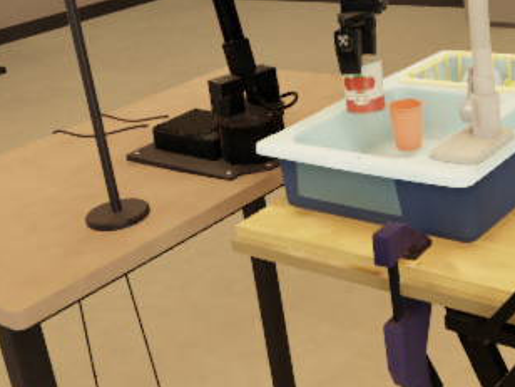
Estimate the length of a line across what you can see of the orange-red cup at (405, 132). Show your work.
True span ≈ 6.3 cm
Endpoints: (405, 99), (405, 150)
Span in pixels = 150 − 99 = 51 px
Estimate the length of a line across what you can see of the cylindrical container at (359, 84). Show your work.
True span ≈ 4.3 cm
Endpoints: (344, 86), (382, 82)
Span in pixels = √((382 − 344)² + (86 − 82)²) = 38 px
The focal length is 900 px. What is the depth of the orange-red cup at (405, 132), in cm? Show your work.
Distance = focal length × true span ÷ span in pixels = 900 × 6.3 ÷ 51 = 111.2 cm
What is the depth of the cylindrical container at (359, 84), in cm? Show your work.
Distance = focal length × true span ÷ span in pixels = 900 × 4.3 ÷ 38 = 101.8 cm
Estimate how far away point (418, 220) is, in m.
0.89
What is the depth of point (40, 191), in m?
1.20
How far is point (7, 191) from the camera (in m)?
1.22
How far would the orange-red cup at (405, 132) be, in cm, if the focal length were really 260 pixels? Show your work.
Distance = focal length × true span ÷ span in pixels = 260 × 6.3 ÷ 51 = 32.1 cm
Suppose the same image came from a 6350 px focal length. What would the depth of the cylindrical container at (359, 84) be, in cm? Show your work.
Distance = focal length × true span ÷ span in pixels = 6350 × 4.3 ÷ 38 = 718.6 cm
